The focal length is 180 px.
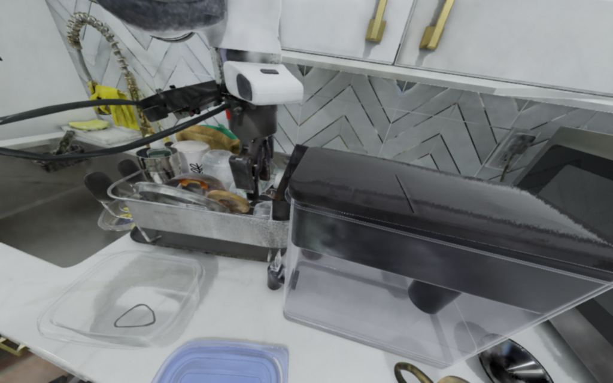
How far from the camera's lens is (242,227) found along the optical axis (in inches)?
12.31

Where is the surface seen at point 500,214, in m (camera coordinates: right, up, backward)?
(0.173, -0.021, -0.160)

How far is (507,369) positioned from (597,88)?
1.291ft

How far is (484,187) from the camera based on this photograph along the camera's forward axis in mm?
206

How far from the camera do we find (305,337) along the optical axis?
0.914 feet

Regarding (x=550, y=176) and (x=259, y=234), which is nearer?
(x=259, y=234)

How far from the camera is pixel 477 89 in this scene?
467 millimetres

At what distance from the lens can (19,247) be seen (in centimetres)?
56.3

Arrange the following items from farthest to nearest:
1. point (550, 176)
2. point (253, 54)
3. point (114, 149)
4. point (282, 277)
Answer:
1. point (550, 176)
2. point (282, 277)
3. point (253, 54)
4. point (114, 149)

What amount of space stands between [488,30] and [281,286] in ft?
1.512

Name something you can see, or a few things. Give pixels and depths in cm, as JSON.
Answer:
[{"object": "brass faucet", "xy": [133, 89], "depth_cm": 62.3}, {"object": "metal dish rack", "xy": [168, 217], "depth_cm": 31.3}, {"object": "black dispenser lid", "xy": [354, 194], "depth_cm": 16.0}, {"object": "clear rectangular container", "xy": [92, 300], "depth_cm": 25.5}, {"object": "white slab", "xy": [113, 132], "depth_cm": 82.1}]

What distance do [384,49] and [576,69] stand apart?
0.216 m

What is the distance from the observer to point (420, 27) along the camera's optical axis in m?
0.223

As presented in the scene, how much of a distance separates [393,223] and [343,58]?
261 mm

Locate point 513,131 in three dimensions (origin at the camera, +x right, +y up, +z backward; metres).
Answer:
(0.569, 0.163, -0.492)

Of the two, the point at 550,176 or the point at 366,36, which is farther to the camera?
the point at 550,176

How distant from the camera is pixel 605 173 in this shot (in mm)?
309

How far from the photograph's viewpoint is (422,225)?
146 mm
